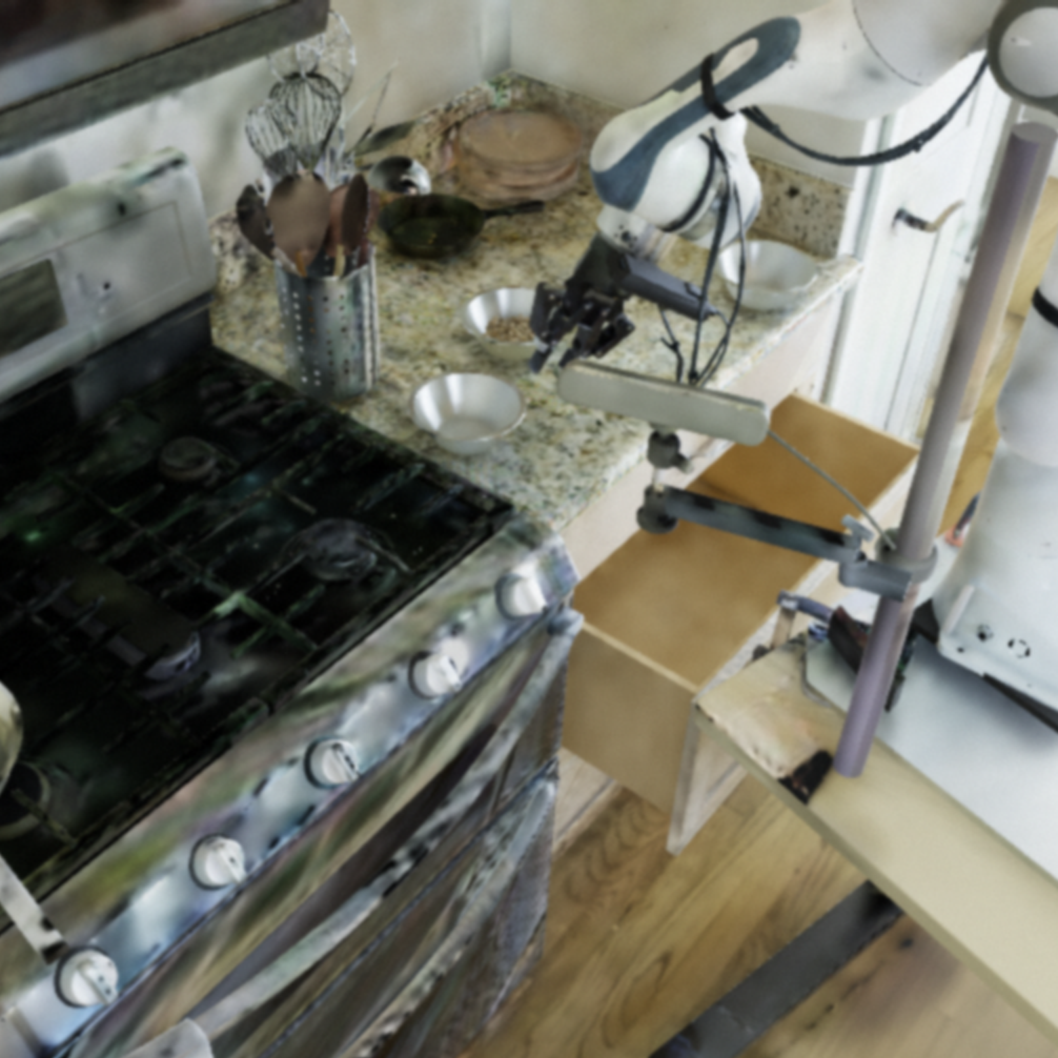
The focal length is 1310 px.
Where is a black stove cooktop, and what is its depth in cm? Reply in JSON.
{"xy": [21, 466], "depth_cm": 150.5}
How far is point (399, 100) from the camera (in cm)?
196.6
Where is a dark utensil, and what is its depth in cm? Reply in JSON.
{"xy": [252, 229], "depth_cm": 149.0}
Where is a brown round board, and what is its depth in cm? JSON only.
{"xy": [555, 147], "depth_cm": 200.5}
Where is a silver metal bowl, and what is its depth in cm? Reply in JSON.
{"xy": [452, 405], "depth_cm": 161.1}
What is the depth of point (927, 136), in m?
1.192
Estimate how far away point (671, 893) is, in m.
2.173
